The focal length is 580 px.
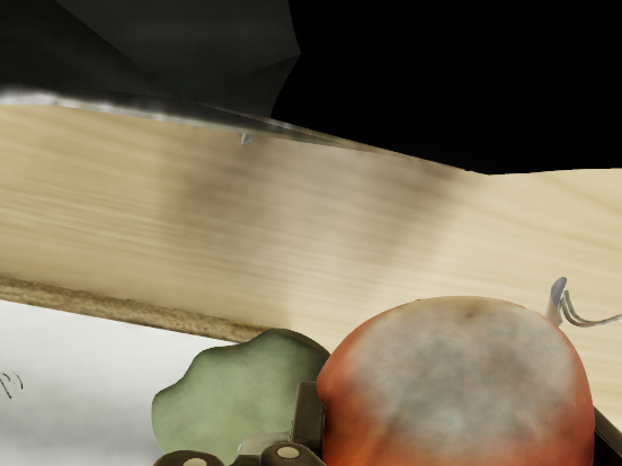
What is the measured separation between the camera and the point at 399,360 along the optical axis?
0.419 feet

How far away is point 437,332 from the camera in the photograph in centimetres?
12.6

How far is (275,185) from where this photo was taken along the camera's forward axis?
0.255 m

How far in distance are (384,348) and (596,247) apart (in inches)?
7.10

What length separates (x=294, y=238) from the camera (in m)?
0.275

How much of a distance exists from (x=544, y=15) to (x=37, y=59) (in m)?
0.015

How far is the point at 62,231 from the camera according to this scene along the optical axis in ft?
0.912

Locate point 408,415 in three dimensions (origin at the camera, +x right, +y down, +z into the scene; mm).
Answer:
(21, 41, 121)

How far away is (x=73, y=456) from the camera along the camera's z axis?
0.404 meters

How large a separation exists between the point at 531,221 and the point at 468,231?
2.7 centimetres

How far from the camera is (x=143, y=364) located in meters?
0.321

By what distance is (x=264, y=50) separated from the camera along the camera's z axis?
0.018m

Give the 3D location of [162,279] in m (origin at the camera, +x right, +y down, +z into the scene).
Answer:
(-0.077, 0.027, 0.297)

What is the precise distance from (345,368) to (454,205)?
0.138 meters

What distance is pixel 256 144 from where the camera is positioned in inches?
9.56

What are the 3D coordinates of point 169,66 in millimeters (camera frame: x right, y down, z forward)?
(-4, -5, 19)
